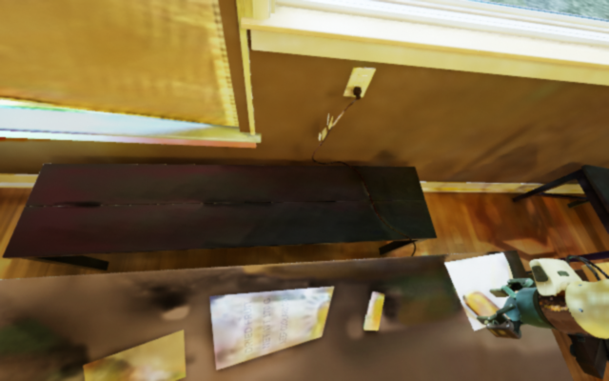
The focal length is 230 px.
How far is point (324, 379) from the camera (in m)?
0.50
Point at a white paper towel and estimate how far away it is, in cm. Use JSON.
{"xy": [485, 267], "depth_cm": 65.7}
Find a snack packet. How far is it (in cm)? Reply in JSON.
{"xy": [255, 332], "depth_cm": 49.3}
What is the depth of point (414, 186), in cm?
109.1
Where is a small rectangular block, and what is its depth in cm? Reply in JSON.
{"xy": [371, 318], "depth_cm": 55.6}
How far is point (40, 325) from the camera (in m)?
0.47
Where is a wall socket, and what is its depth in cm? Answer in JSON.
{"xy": [360, 79], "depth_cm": 77.9}
